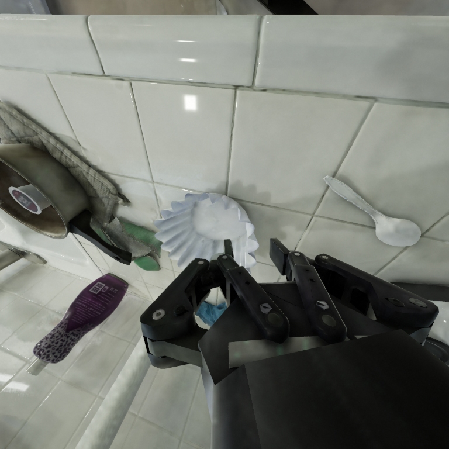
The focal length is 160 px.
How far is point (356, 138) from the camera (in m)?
0.139
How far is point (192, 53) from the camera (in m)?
0.134
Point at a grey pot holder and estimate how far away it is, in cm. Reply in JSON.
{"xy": [17, 125], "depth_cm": 22.1}
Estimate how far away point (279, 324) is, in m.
0.061
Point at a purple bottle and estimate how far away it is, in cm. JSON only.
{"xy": [106, 297], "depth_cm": 44.5}
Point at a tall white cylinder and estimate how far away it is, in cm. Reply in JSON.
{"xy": [96, 432], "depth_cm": 27.5}
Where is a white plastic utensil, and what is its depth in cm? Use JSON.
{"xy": [384, 230], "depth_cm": 16.7}
